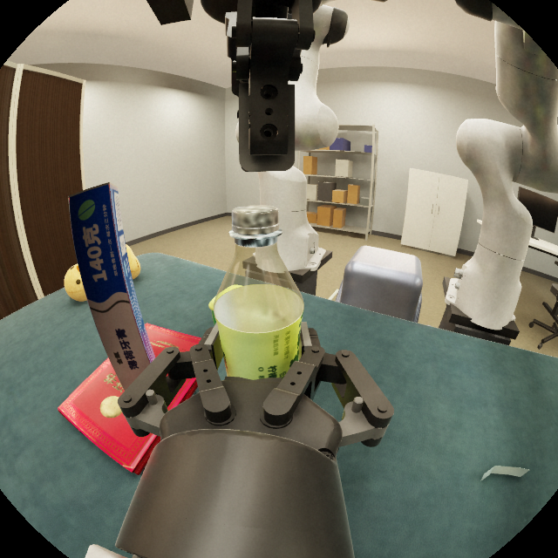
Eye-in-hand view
The camera sees pixel column 68, row 168 at a depth of 90.5 cm.
Comparing pixel column 469, row 312 with the long carton box at column 122, row 336, the object at greater depth is pixel column 469, row 312.
Out of pixel column 38, row 284 and pixel column 82, row 368, the one further from the camera is pixel column 38, row 284.
In camera coordinates, pixel column 280, row 128 has a depth of 7.5 cm.
Looking through the camera, pixel column 162, row 268 is about 61.3 cm away.
The distance separating the long carton box at column 122, row 336 and pixel column 68, row 168 is roughly 143.2 cm.
The z-distance from the camera to pixel column 478, row 424 is 18.4 cm.
